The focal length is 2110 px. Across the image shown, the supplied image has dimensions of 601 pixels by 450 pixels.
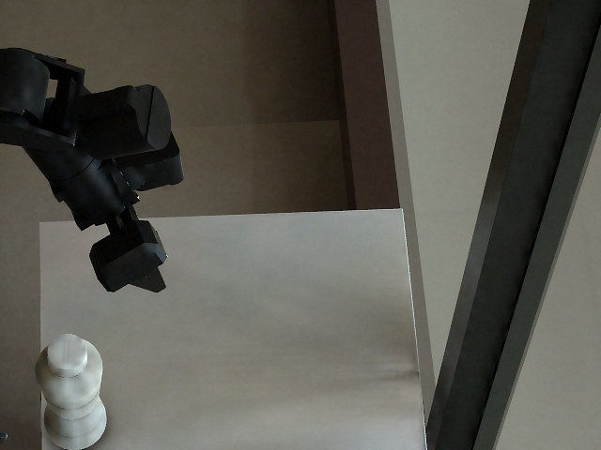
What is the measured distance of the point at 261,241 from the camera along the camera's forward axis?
7.580ft

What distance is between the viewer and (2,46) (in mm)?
3286

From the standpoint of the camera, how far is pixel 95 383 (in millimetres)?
2067

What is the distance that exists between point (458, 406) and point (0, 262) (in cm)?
108.2

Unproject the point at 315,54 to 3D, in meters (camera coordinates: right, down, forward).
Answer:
(0.023, -0.266, 3.302)

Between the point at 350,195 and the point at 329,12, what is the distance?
1.142 feet

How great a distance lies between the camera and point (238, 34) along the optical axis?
3314 millimetres

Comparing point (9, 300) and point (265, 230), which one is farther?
point (9, 300)

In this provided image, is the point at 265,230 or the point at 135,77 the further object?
the point at 135,77

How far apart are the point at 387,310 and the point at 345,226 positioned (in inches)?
4.39

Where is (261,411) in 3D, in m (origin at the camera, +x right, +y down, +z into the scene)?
(-0.041, 0.195, 2.216)

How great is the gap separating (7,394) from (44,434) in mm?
831

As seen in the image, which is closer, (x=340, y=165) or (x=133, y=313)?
(x=133, y=313)

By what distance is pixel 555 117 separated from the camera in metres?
1.706

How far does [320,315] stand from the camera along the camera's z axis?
227.1 cm

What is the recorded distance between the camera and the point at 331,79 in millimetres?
3282

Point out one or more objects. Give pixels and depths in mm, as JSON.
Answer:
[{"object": "bottle", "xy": [81, 426], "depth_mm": 2141}]

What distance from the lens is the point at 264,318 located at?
2267mm
